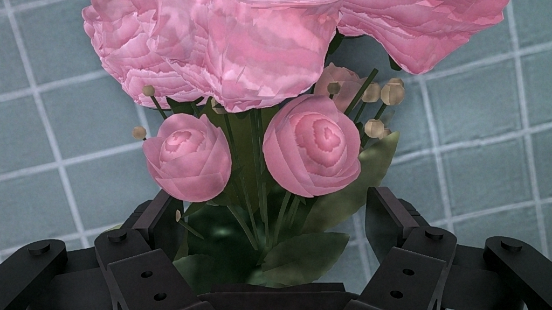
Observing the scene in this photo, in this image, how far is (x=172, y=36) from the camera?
0.297 ft

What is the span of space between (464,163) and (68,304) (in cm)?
18.7

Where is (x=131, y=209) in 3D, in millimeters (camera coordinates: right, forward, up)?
(-77, 202, -29)

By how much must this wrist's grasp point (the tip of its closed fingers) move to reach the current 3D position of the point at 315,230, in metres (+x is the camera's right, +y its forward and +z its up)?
(0.017, 0.005, -0.011)

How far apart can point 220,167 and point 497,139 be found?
15.6 centimetres

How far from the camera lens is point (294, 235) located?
164mm

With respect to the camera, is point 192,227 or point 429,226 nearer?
point 429,226

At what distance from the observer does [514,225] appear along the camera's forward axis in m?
0.205

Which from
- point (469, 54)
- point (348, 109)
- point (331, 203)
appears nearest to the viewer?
point (348, 109)

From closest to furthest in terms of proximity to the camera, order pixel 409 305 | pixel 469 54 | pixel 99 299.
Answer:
1. pixel 409 305
2. pixel 99 299
3. pixel 469 54

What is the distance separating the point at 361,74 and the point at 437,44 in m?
0.090

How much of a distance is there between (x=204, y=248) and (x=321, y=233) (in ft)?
0.159

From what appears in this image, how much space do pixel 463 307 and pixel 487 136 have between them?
121 millimetres

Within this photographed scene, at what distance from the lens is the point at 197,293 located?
147 mm

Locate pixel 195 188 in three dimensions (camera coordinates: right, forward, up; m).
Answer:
(-0.024, 0.114, -0.010)

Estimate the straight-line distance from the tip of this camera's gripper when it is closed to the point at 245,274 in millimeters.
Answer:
36

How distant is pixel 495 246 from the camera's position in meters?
0.102

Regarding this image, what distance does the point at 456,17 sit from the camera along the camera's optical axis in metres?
0.092

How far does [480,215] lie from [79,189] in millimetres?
215

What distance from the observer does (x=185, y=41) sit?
0.093m

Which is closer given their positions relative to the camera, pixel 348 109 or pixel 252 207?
pixel 348 109

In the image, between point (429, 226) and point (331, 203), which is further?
point (331, 203)

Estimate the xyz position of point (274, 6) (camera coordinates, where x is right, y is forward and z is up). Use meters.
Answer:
(0.000, 0.078, 0.031)

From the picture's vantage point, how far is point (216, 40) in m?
0.082

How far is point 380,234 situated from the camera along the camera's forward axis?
0.439 ft

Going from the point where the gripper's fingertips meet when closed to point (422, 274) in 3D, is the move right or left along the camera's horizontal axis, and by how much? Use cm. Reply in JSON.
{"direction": "right", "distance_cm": 3.2}

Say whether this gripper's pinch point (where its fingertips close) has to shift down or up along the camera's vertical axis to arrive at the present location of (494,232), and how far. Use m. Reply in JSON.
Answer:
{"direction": "down", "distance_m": 0.021}
